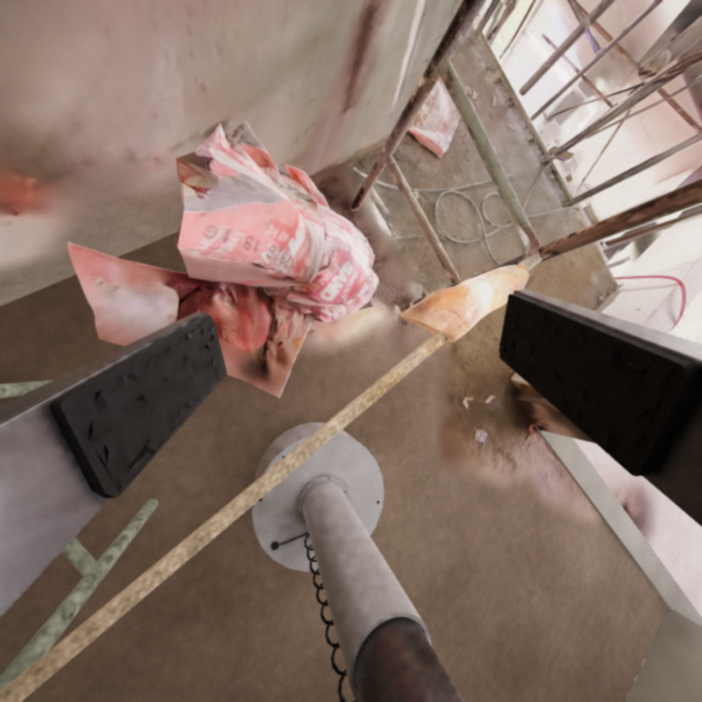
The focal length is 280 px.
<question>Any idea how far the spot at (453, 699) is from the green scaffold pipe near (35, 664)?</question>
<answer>64.1 cm</answer>
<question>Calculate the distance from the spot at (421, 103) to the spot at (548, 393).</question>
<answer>110.4 cm</answer>
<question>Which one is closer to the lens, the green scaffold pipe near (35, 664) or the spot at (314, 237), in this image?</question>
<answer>It looks like the green scaffold pipe near (35, 664) is nearer.</answer>
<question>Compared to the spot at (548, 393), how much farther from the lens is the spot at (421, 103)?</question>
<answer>About 77.9 cm further away.</answer>
